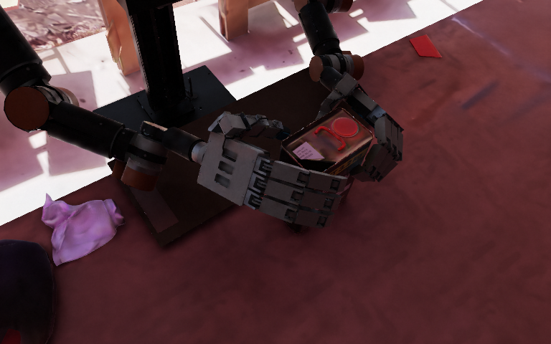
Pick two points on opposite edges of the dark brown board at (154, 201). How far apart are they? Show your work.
Physical size ≈ 4.9 cm
Edges: (143, 209), (162, 197)
Size in pixels = √((162 - 143)² + (209 - 197)²) = 22 px
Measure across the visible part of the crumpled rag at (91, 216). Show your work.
Physical size ≈ 14.4 cm
Edges: (53, 228), (119, 209)
Size in pixels = √((119 - 53)² + (228 - 209)²) = 69 px
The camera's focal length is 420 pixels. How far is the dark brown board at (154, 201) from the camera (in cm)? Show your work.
Depth = focal length · physical size / size in pixels = 420 · 4.9 / 22 = 93.5 cm
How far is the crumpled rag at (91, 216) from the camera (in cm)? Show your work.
Depth = focal length · physical size / size in pixels = 420 · 14.4 / 69 = 87.7 cm
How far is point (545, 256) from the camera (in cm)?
95.6
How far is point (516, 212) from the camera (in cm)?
101.9
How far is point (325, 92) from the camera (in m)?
1.183
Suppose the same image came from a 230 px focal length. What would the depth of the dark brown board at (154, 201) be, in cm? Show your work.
Depth = focal length · physical size / size in pixels = 230 · 4.9 / 22 = 51.2 cm
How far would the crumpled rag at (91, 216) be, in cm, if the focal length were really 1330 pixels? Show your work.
Depth = focal length · physical size / size in pixels = 1330 · 14.4 / 69 = 277.6 cm
